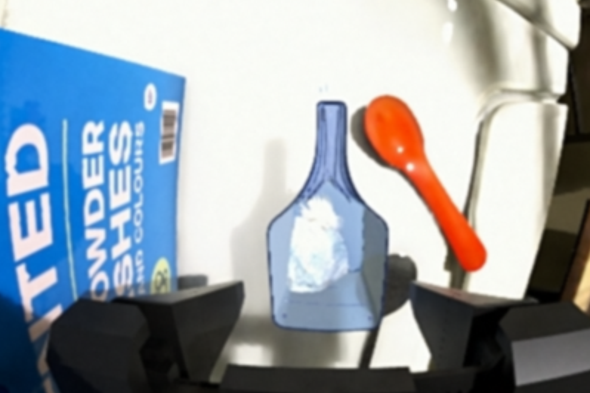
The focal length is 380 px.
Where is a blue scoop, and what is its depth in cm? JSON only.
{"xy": [324, 287], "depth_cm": 24.9}
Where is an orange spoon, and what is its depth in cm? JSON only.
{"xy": [388, 129], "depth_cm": 25.3}
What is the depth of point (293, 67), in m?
0.25
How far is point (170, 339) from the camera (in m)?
0.12
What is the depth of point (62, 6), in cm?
23.8
